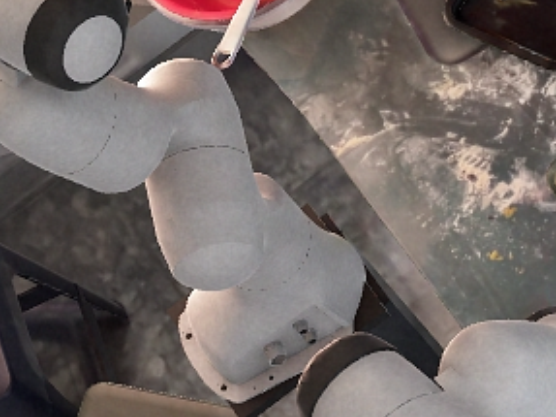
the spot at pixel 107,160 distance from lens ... 289 cm
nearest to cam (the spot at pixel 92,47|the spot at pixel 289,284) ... the spot at pixel 92,47
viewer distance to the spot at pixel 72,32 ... 273 cm
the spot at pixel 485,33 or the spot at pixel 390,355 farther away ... the spot at pixel 485,33
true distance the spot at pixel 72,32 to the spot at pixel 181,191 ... 32 cm
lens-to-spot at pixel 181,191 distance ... 300 cm
